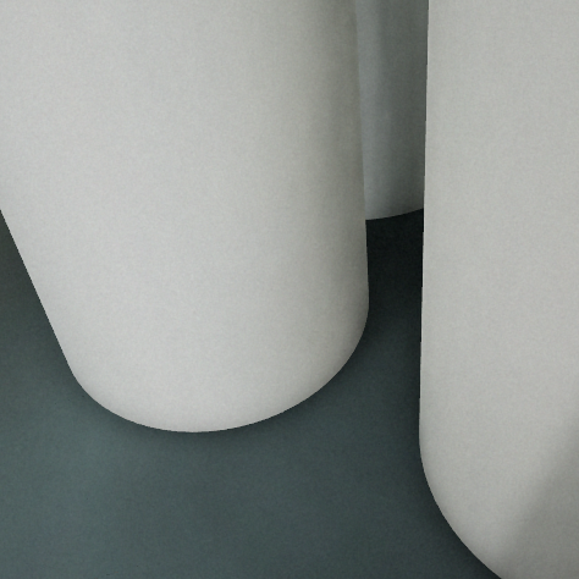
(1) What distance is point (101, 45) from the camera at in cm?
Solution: 12.8 centimetres.
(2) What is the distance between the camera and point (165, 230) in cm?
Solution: 15.5 centimetres.
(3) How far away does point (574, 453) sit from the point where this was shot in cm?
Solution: 13.0 centimetres.
